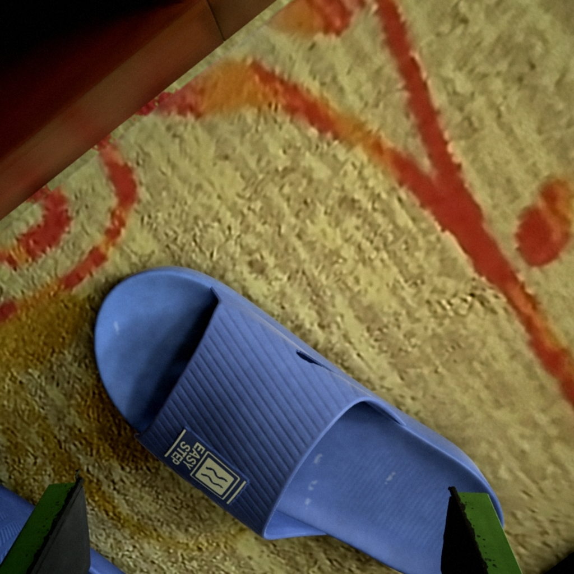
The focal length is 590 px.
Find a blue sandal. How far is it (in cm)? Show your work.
Location: (225, 420)
Edges: (232, 515), (336, 366)
Size in pixels = sqrt((336 - 232)^2 + (515 - 366)^2) = 182 px
Physical size: about 10.4 cm
Depth = focal length * physical size / size in pixels = 590 * 10.4 / 182 = 33.7 cm
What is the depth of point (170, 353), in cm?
36.2
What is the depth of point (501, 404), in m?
0.39
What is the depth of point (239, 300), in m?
0.35
